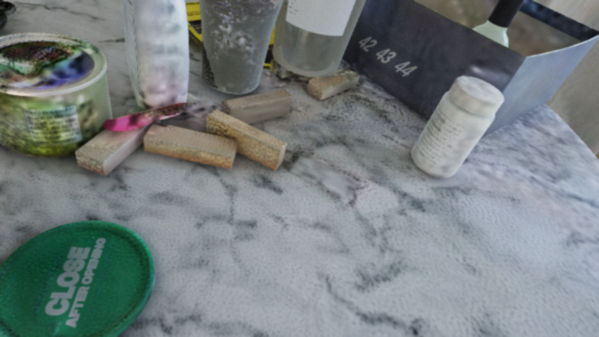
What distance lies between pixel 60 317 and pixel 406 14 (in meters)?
0.432

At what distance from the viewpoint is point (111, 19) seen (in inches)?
18.52

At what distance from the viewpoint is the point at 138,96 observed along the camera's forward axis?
0.338 metres

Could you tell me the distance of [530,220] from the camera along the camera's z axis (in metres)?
0.365

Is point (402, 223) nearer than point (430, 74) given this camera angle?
Yes

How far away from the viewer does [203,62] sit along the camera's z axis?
0.395m

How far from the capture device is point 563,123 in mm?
546

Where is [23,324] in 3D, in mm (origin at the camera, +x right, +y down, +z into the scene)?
(-147, 84, 196)

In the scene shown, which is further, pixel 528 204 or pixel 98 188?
pixel 528 204

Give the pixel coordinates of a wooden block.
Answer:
[100, 149]

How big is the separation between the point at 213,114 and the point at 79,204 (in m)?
0.130

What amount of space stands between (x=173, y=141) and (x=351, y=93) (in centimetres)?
24.7

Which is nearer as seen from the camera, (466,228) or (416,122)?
(466,228)

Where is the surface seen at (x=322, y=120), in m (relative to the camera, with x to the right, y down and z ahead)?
(0.026, -0.054, 0.410)

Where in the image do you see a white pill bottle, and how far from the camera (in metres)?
[444, 156], 0.361 metres

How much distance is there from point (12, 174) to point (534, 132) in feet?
1.928

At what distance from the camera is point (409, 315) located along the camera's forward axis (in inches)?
10.17

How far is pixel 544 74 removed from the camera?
16.99 inches

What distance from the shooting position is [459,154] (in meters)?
0.357
